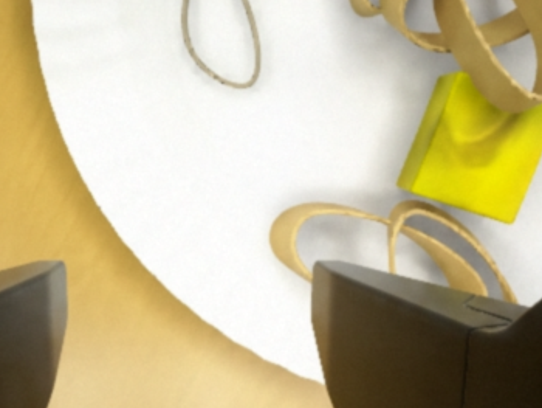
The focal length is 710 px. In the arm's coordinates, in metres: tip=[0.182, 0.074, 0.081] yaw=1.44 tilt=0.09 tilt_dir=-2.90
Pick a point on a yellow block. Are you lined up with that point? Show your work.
Yellow block: pixel (483, 149)
Spot straight below the gripper: (195, 219)
Offset right in the image ≈ 0.071 m
Offset up in the image ≈ 0.018 m
Image right, in the arm's axes = (cos(yaw), sin(yaw)) = (cos(1.44), sin(1.44)) = (0.130, 0.991)
Image up, in the arm's axes = (-sin(yaw), cos(yaw)) = (-0.991, 0.130)
Move = offset right * image right + offset up * image up = 0.071 * (0.130, 0.991) + 0.018 * (-0.991, 0.130) = (-0.009, 0.073) m
Target = tip + move = (0.182, 0.074) + (-0.009, 0.073) = (0.173, 0.147) m
Length of the move = sqrt((-0.009)^2 + 0.073^2) = 0.074 m
Lined up (within 0.02 m)? 0.074 >= 0.02, so no
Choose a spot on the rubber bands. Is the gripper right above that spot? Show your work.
Rubber bands: pixel (428, 208)
Spot straight below the gripper: (195, 219)
Offset right in the image ≈ 0.061 m
Offset up in the image ≈ 0.003 m
Image right, in the arm's axes = (cos(yaw), sin(yaw)) = (cos(1.44), sin(1.44)) = (0.130, 0.991)
Image up, in the arm's axes = (-sin(yaw), cos(yaw)) = (-0.991, 0.130)
Move = offset right * image right + offset up * image up = 0.061 * (0.130, 0.991) + 0.003 * (-0.991, 0.130) = (0.005, 0.061) m
Target = tip + move = (0.182, 0.074) + (0.005, 0.061) = (0.187, 0.135) m
Length of the move = sqrt(0.005^2 + 0.061^2) = 0.061 m
Lined up (within 0.02 m)? 0.061 >= 0.02, so no
